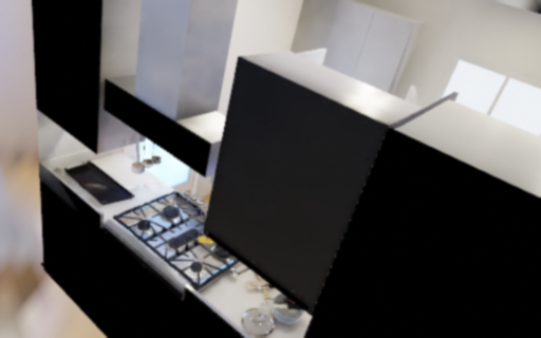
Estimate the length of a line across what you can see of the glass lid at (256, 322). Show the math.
Real size ~ 17.5 cm
Edge pixels: (242, 322), (274, 322)
Size in the image = 274 - 242 = 32 px
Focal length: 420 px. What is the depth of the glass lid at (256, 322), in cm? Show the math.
Depth = focal length * real size / size in the image = 420 * 17.5 / 32 = 229.7 cm
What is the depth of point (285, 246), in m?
1.678
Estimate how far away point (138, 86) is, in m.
1.969
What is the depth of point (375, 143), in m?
1.323
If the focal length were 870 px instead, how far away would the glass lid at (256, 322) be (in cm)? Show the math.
Depth = focal length * real size / size in the image = 870 * 17.5 / 32 = 475.8 cm
